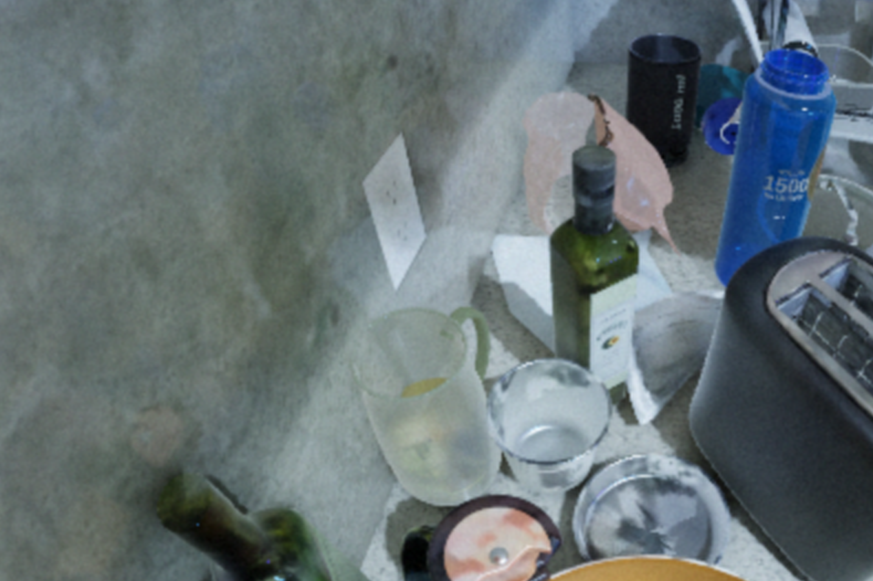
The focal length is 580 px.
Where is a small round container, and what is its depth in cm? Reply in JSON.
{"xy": [560, 447], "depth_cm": 51.7}
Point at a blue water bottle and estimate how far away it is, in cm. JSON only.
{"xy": [765, 135], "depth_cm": 49.4}
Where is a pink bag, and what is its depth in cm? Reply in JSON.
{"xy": [549, 140], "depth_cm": 69.7}
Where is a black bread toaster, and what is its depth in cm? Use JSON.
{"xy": [810, 358], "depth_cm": 33.9}
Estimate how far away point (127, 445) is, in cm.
20.4
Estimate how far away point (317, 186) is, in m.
0.341
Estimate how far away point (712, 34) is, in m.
1.023
